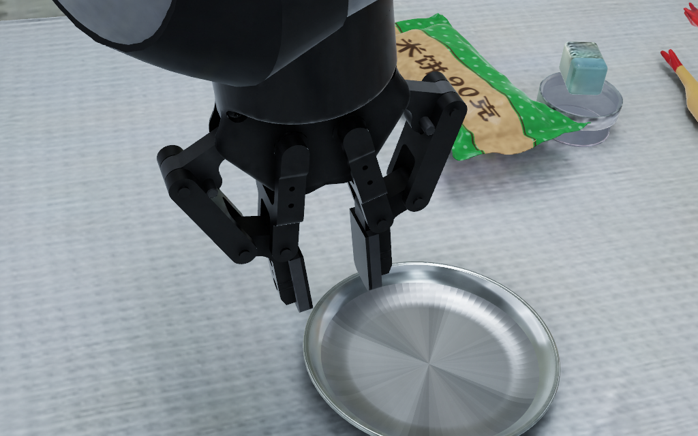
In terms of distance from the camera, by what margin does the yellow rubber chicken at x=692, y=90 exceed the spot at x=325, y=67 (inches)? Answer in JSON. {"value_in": 15.9}
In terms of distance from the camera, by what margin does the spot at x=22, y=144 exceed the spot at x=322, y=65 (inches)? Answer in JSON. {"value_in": 12.6}
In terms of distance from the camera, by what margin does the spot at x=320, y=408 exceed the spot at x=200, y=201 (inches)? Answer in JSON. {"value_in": 4.6}
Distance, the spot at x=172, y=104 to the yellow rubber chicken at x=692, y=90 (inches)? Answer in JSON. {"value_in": 14.9}
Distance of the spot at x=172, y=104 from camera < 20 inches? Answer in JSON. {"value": false}
